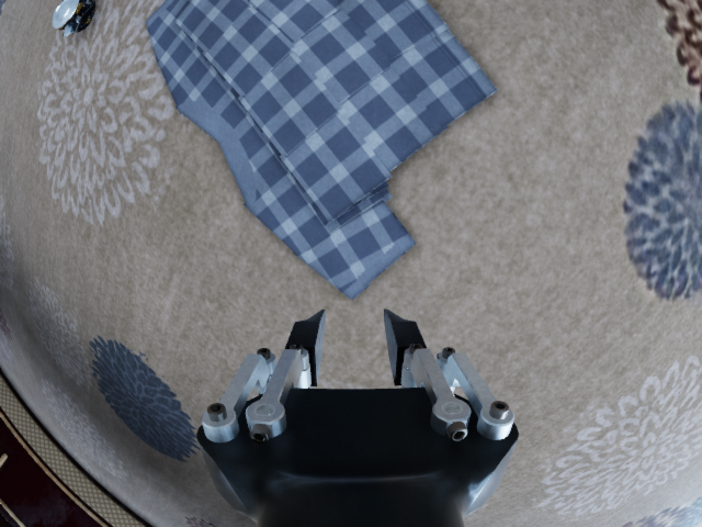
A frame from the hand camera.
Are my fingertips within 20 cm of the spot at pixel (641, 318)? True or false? False
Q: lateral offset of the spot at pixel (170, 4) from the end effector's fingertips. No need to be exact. 23 cm to the left
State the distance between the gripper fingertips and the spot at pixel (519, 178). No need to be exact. About 22 cm
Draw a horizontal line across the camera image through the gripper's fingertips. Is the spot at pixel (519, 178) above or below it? Above
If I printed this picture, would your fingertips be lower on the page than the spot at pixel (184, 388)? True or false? False
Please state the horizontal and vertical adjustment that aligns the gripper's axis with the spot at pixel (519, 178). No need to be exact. 16 cm to the right, 9 cm up
